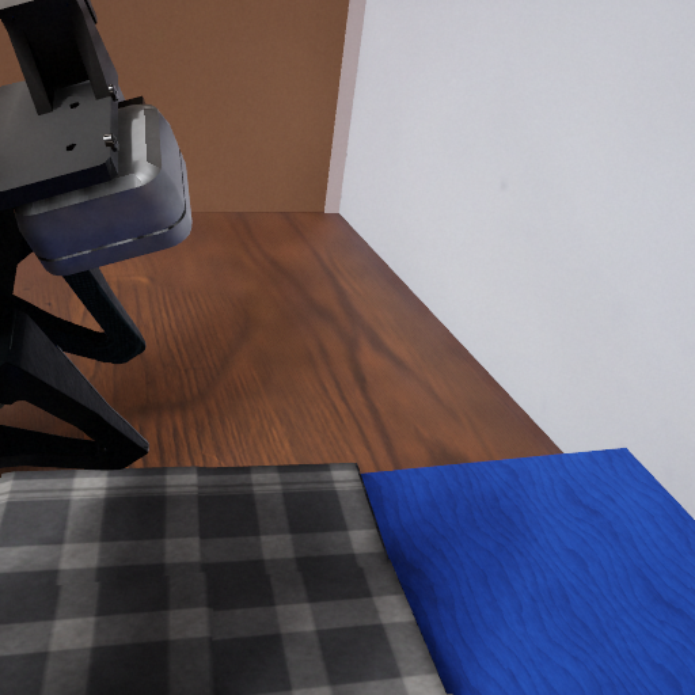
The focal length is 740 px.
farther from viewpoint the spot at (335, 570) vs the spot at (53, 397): the spot at (335, 570)
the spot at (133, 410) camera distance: 581 millimeters
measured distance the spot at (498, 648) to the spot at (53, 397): 197 millimeters
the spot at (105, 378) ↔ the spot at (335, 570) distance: 368 millimeters
